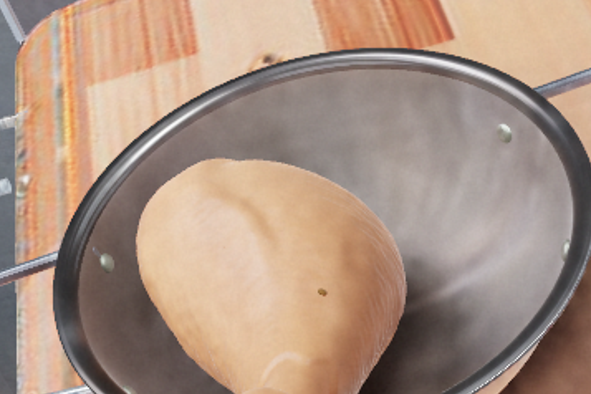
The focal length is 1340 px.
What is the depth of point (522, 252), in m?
0.25
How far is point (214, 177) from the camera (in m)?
0.24
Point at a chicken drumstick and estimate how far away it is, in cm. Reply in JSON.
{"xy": [292, 305], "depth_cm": 21.6}
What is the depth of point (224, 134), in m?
0.28
